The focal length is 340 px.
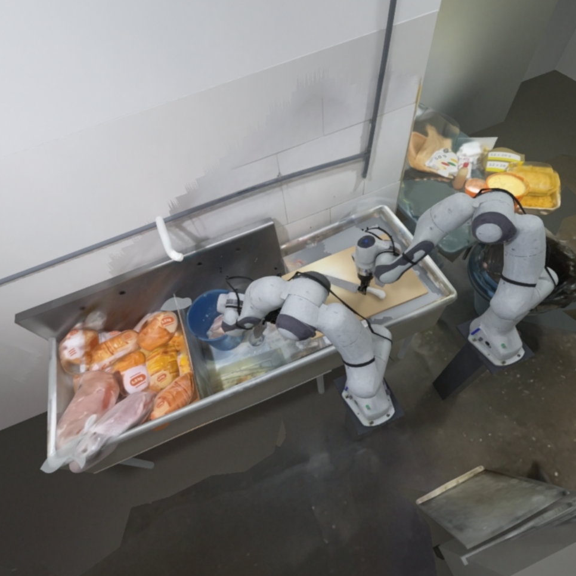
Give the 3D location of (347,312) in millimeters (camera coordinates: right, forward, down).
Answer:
(169, 967, 68)

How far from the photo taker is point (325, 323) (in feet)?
3.143

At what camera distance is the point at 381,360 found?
1.104 metres

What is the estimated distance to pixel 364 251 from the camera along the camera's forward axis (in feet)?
4.410

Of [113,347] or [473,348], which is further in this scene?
[113,347]

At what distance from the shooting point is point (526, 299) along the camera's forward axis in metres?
1.142

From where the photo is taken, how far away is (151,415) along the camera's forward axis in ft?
4.809

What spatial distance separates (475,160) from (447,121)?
0.414 m

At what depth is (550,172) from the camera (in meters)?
1.909

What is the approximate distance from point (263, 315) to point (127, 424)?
0.809m

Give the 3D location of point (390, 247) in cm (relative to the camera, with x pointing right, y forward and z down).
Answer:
(40.3, 134.9, -16.0)

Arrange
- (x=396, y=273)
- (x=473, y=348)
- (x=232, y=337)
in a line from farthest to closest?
1. (x=232, y=337)
2. (x=473, y=348)
3. (x=396, y=273)

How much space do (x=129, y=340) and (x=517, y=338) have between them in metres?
1.749

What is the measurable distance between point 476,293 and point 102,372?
2.165m

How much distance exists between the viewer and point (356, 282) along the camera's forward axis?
5.518 feet

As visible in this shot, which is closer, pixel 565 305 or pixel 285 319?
pixel 285 319

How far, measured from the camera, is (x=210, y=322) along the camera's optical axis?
193.5 centimetres
